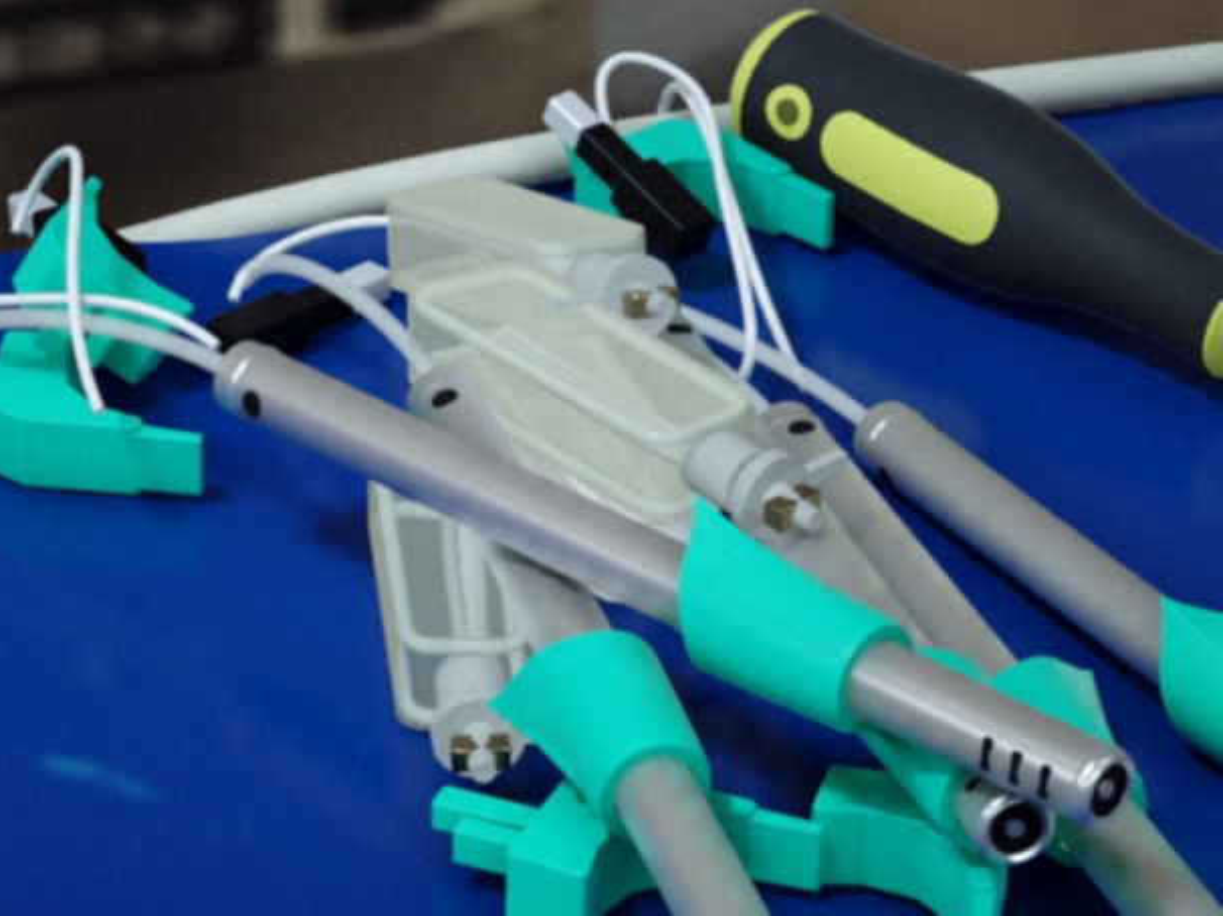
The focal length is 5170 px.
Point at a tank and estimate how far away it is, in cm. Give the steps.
Location: (594, 360)
Edge pixels: (574, 477), (657, 337)
Size in pixels = sqrt((657 - 574)**2 + (477 - 337)**2) = 163 px
True size ~ 1.9 cm
Depth = focal length * true size / size in pixels = 5170 * 1.9 / 163 = 60.3 cm
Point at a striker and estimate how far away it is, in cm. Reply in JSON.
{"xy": [687, 220], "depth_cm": 65.5}
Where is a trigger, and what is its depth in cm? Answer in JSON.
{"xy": [35, 410], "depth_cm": 61.6}
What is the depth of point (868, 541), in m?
0.59
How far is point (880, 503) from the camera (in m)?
0.60
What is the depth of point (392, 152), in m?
0.69
